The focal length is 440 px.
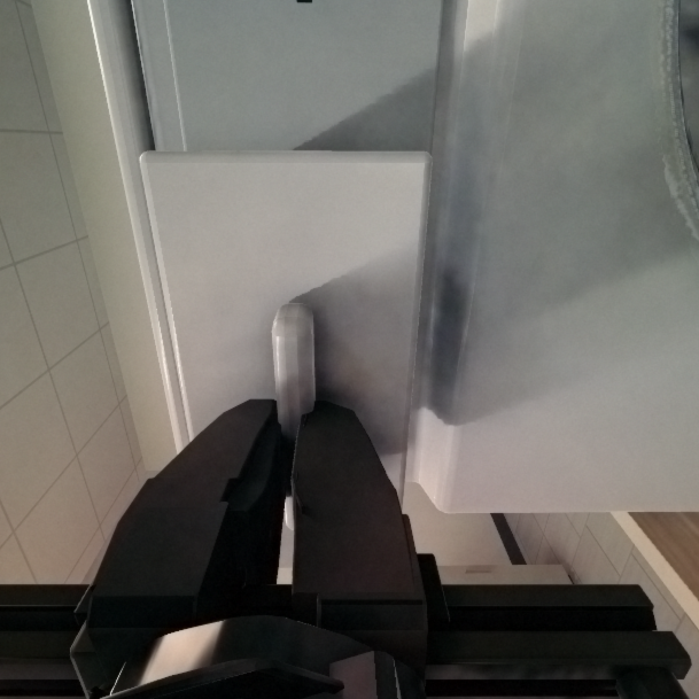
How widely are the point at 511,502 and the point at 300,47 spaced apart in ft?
0.514

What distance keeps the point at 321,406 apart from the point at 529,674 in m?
0.050

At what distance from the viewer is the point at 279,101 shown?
0.117 metres

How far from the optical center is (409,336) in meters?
0.087

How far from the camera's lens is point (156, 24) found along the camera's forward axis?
11.1 centimetres

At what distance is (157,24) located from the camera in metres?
0.111

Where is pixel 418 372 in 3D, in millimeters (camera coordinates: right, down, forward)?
(24, 8, 155)

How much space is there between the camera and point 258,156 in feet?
0.239

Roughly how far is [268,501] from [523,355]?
0.322ft

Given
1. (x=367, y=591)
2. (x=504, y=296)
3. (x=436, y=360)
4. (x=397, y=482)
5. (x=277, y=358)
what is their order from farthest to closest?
1. (x=436, y=360)
2. (x=504, y=296)
3. (x=397, y=482)
4. (x=277, y=358)
5. (x=367, y=591)

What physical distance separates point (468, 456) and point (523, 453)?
0.061 feet

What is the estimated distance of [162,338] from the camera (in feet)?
0.472

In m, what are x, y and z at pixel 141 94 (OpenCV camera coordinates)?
(-0.056, -0.068, 0.117)

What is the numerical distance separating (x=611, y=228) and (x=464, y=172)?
42 mm

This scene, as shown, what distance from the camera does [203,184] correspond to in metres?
0.074

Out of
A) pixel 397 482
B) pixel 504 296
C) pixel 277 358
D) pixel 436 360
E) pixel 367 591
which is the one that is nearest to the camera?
pixel 367 591

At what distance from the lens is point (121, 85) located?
0.114 metres

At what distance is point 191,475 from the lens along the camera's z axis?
0.062 metres

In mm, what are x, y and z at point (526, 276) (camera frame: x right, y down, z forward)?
(49, -20, 124)

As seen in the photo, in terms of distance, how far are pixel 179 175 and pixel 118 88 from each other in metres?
0.065

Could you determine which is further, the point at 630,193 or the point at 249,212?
the point at 630,193

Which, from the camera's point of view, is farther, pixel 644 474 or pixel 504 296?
pixel 644 474

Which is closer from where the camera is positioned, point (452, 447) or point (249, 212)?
point (249, 212)
